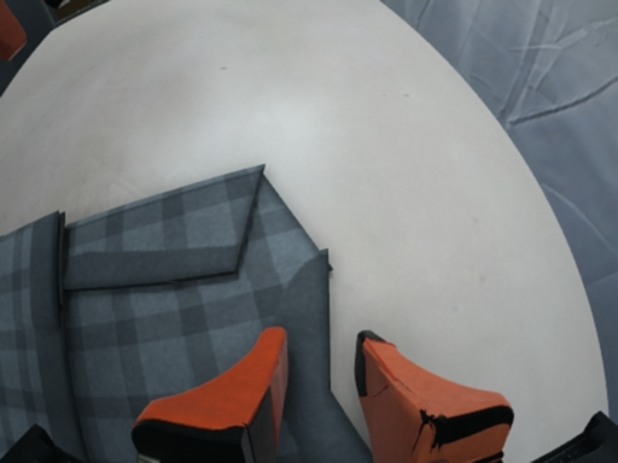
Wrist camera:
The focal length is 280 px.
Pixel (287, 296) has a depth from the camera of 0.13 metres.
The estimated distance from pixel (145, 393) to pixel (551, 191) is 0.43 metres.
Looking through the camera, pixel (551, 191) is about 0.26 metres away.
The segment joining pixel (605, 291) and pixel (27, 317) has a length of 0.52 metres.
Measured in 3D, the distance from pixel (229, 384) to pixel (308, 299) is 0.07 metres.
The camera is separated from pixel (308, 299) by 0.13 metres.
